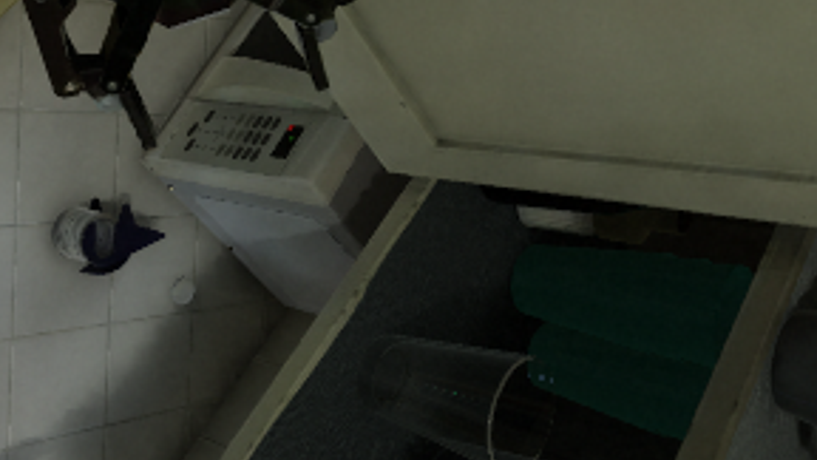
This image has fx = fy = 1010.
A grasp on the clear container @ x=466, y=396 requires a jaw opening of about 7.4cm.
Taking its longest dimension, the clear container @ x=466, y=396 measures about 15.0cm.
